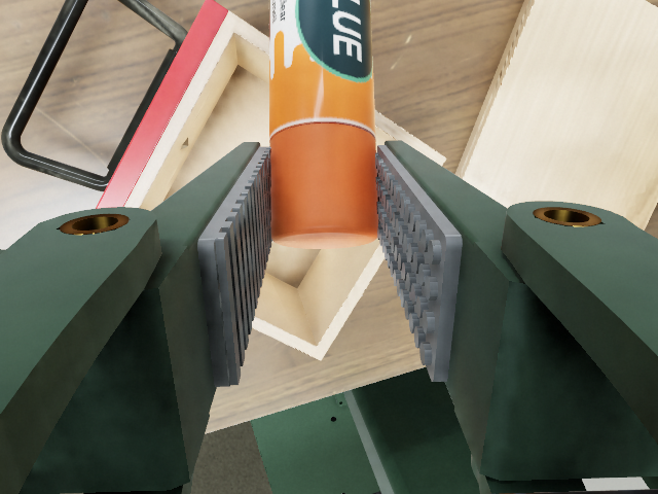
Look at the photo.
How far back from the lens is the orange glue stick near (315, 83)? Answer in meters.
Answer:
0.107 m.
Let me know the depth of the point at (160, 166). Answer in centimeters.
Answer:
Looks like 19.0 cm.
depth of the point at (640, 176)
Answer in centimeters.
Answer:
I'd estimate 31.8 cm.
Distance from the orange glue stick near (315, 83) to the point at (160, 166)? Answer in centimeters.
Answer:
Roughly 10.7 cm in a straight line.
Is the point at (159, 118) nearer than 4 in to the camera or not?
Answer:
no
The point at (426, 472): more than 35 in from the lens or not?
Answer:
no
